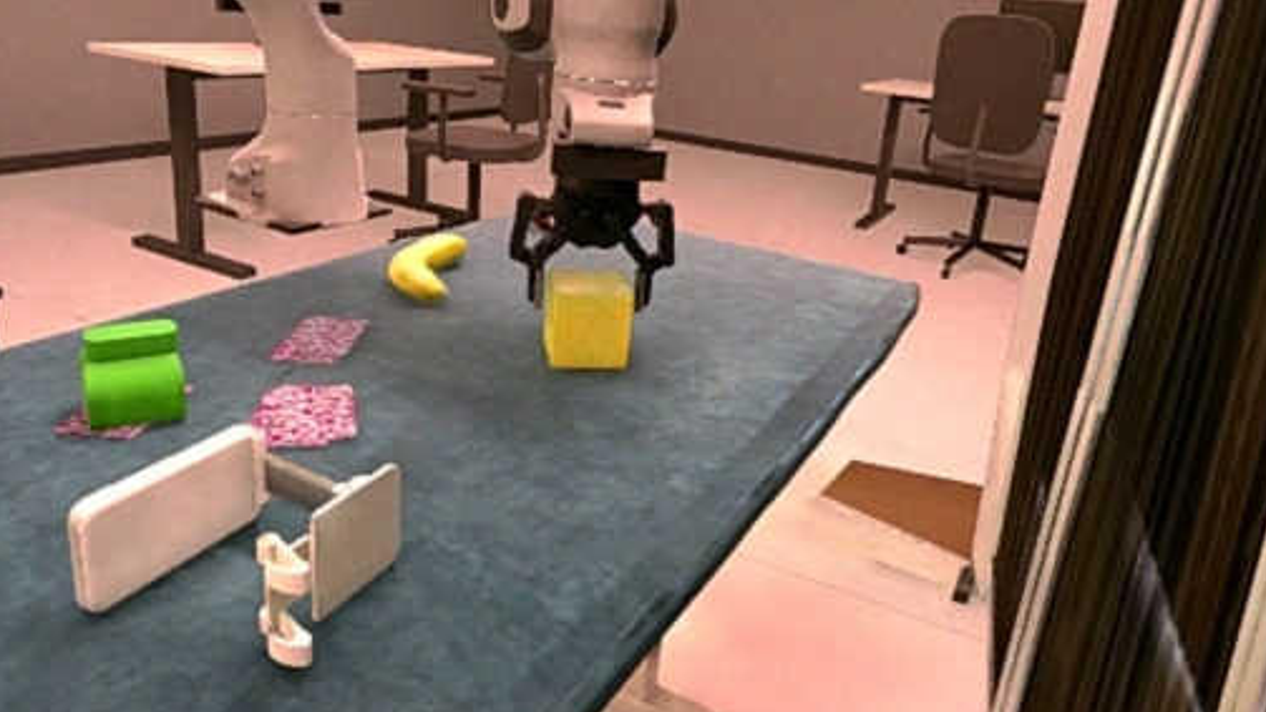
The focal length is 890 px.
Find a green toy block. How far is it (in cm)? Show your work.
Position in the image: (122, 376)
Opposite edges: (125, 324), (138, 424)
Apparent size = √((138 - 125)² + (424 - 324)²) = 101 px
Physical size ≈ 7.6 cm
Depth = focal length · physical size / apparent size = 890 · 7.6 / 101 = 67.0 cm
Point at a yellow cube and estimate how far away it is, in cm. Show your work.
Position in the image: (605, 298)
Opposite edges: (585, 366), (591, 272)
Apparent size = √((591 - 585)² + (366 - 272)²) = 94 px
Physical size ≈ 8.9 cm
Depth = focal length · physical size / apparent size = 890 · 8.9 / 94 = 84.3 cm
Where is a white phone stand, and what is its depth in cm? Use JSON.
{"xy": [215, 501], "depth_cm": 50.3}
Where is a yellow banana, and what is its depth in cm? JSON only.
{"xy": [444, 250], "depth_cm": 101.3}
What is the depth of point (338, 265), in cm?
101.5
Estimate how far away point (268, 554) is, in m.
0.422
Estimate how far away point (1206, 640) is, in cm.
68.1
